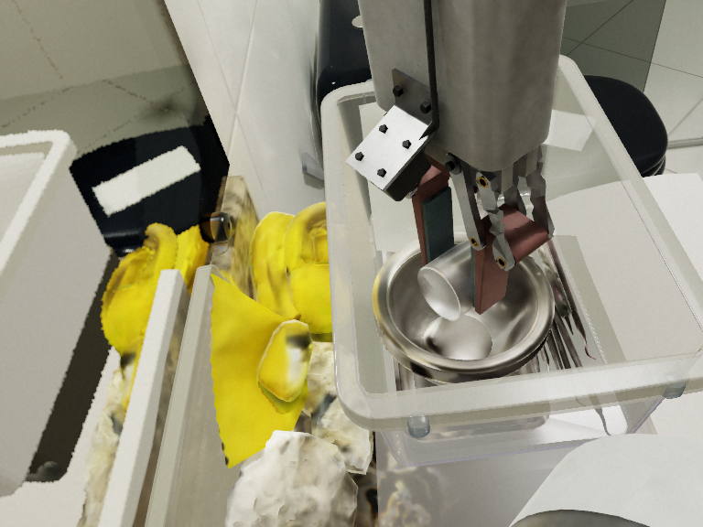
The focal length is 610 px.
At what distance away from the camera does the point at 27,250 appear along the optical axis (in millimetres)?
247

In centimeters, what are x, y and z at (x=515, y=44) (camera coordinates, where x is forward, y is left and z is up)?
(21.1, -5.7, 7.6)

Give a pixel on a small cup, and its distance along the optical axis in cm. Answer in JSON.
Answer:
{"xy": [445, 274], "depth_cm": 34.9}

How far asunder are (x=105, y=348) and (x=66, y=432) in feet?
0.163

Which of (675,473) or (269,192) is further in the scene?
(269,192)

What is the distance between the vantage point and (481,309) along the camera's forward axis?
1.153ft

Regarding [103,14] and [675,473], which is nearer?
[675,473]

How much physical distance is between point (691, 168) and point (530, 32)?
180.0 centimetres

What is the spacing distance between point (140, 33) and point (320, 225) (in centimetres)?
20.9

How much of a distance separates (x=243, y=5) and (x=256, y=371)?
45.4cm

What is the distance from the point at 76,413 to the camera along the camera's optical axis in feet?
0.880

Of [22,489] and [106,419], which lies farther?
[106,419]

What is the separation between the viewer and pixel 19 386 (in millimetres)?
233

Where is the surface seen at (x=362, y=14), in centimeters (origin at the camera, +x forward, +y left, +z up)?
(26.0, -0.5, 10.6)

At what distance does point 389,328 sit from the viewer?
36.8cm

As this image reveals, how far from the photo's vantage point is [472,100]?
0.231m

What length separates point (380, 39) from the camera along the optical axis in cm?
26.0

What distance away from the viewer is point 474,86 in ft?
0.740
